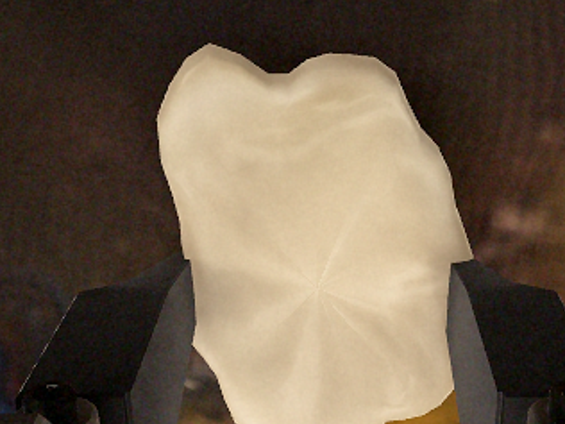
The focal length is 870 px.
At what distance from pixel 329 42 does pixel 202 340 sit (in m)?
0.054

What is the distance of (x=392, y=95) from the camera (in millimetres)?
123

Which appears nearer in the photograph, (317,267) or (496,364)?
(496,364)

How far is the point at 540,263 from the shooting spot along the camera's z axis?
0.164 m

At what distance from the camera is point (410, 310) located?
139mm

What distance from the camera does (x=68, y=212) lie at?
16.3 cm

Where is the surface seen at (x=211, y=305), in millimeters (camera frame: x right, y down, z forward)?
(-12, 15, 143)

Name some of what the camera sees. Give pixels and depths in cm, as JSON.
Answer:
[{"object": "battered slice", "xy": [261, 183], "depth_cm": 13.2}]

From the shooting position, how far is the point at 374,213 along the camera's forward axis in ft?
0.436

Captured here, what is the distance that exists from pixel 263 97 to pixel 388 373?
5.1cm

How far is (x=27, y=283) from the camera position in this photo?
17.2 centimetres

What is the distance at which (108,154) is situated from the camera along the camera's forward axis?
0.513 ft

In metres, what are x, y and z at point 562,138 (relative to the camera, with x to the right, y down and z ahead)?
(0.049, -0.013, 0.150)

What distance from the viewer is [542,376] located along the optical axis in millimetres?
97

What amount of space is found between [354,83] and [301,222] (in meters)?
0.025

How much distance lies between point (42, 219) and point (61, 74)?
30 millimetres

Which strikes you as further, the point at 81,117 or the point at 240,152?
the point at 81,117

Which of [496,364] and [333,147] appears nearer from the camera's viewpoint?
[496,364]
